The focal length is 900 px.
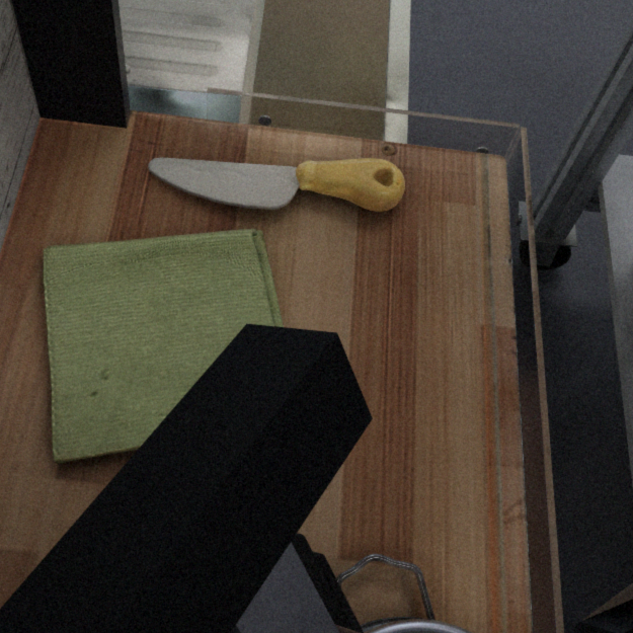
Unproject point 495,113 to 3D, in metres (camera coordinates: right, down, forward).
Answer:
(0.237, -0.268, 1.187)

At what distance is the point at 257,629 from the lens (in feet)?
0.57

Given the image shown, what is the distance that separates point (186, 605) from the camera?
6.15 inches

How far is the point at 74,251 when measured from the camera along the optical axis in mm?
416

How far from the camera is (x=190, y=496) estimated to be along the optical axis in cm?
16.1

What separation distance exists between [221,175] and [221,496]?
30.3 centimetres

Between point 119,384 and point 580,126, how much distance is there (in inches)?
24.82

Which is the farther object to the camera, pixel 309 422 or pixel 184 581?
pixel 309 422

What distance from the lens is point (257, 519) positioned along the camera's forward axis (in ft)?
0.56

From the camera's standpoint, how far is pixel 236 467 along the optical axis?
0.16 meters

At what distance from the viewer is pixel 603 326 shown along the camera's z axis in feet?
3.43

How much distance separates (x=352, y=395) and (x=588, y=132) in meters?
0.72

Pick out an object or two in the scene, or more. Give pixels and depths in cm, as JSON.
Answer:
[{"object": "toy knife", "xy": [373, 187], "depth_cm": 43.9}]

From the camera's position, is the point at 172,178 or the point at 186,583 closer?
the point at 186,583

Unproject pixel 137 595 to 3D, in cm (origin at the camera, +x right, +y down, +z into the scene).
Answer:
(-2.9, 4.6, 14.7)

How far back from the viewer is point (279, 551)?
17.6 cm

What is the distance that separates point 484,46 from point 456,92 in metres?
0.10

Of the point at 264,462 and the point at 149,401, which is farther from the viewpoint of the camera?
the point at 149,401
